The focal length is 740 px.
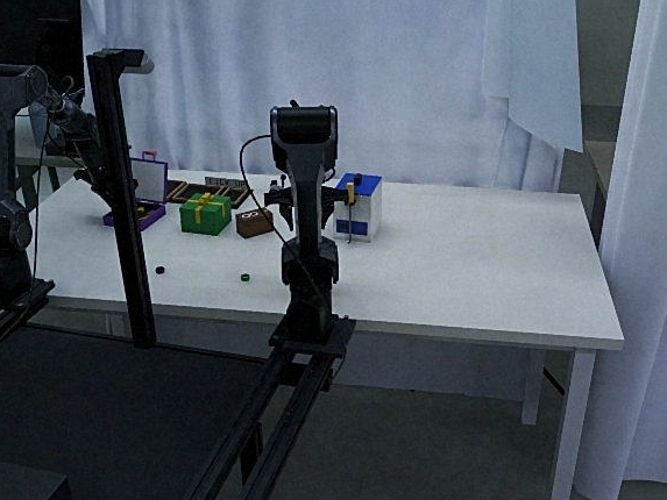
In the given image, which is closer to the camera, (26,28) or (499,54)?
(499,54)

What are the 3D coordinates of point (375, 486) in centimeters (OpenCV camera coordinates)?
(11.7, 65.4, 204.4)

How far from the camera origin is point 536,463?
210.1 cm

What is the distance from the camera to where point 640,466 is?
6.464ft

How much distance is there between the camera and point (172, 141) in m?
2.091

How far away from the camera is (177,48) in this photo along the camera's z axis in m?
1.971

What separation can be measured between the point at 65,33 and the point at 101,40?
18.6 centimetres

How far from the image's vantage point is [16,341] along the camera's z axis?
1.386 meters

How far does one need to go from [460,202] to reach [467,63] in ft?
1.168

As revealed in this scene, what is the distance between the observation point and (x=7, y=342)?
4.537 ft

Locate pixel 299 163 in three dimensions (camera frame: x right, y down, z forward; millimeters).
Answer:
(-48, -125, 1071)

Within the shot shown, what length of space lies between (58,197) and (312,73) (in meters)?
0.729

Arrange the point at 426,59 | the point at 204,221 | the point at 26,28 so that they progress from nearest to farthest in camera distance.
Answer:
the point at 204,221 → the point at 426,59 → the point at 26,28

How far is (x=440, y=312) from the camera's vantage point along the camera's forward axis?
1.442 meters

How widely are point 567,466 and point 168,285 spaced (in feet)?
3.034

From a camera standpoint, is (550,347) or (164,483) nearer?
(164,483)

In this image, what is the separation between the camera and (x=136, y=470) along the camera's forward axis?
109.0 centimetres

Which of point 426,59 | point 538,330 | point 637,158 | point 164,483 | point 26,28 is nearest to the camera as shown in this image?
point 164,483

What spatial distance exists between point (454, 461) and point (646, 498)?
53.2 cm

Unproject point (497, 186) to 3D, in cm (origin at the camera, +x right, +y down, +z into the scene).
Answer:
(44.8, -17.3, 198.5)

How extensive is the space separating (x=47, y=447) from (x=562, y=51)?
4.607 ft

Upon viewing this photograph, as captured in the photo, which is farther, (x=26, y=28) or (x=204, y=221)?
(x=26, y=28)

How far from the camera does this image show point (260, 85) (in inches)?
77.64
